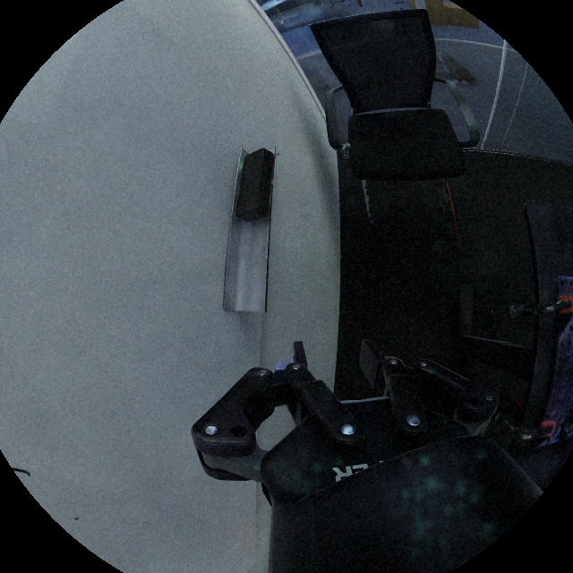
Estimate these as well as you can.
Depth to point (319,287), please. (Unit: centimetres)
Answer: 82.2
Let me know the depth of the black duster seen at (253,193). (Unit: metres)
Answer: 0.325
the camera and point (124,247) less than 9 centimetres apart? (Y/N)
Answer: N
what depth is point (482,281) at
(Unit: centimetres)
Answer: 84.7
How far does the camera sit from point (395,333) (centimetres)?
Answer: 102.7
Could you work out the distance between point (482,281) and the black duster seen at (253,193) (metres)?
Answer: 1.166
